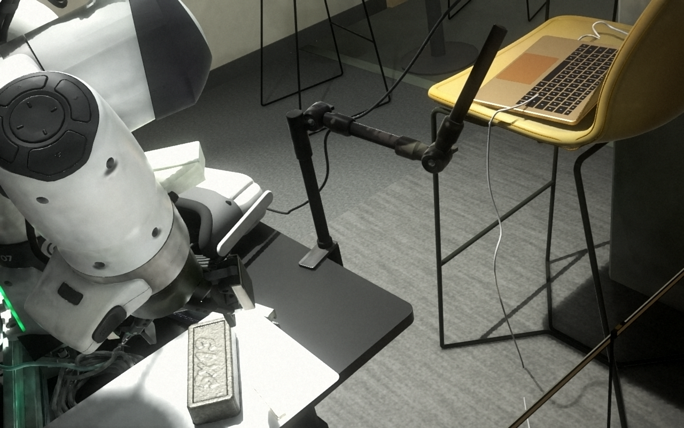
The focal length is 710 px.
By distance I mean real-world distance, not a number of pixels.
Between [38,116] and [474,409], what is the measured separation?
146.4cm

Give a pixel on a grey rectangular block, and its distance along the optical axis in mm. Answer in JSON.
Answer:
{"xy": [216, 349], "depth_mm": 797}

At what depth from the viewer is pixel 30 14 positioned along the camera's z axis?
77.3cm

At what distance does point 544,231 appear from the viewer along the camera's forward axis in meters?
2.201

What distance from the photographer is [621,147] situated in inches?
68.10

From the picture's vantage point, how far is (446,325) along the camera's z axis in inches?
76.52

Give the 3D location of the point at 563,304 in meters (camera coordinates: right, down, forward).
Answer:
(0.601, 0.244, 1.928)

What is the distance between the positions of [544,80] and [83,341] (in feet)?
3.501

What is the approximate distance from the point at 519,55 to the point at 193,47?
1.124 metres

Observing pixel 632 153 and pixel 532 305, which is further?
pixel 532 305

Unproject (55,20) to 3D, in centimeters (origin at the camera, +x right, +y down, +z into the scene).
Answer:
(-20.4, -13.8, 50.6)

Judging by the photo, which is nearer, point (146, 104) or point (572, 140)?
point (146, 104)

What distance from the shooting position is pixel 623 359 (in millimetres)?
1734

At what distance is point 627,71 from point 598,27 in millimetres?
512

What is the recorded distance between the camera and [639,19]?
3.382 feet

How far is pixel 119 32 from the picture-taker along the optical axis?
1.615ft

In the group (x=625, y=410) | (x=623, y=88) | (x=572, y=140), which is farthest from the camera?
(x=625, y=410)

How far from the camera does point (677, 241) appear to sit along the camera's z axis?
1730 millimetres
